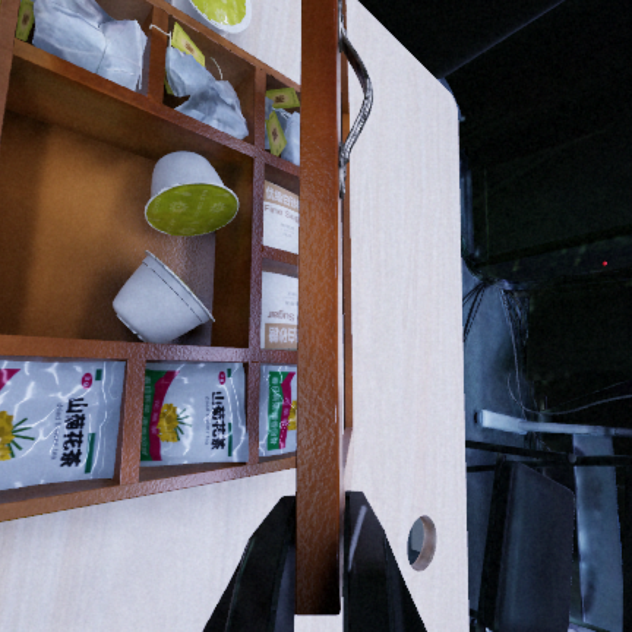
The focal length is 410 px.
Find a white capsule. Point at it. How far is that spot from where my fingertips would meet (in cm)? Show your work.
Where the fingertips would meet: at (325, 501), depth ≈ 11.0 cm
White capsule: at (174, 212), depth ≈ 24.0 cm
Forward = object depth - fingertip depth = 24.0 - 11.0 = 13.0 cm
Right of the fingertips ≈ -9.5 cm
Down from the fingertips ≈ -10.9 cm
Total distance = √(forward² + right² + down²) = √(13.0² + (-9.5)² + (-10.9)²) = 19.4 cm
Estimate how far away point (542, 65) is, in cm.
145.3
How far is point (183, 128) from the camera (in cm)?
22.8
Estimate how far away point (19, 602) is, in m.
0.194
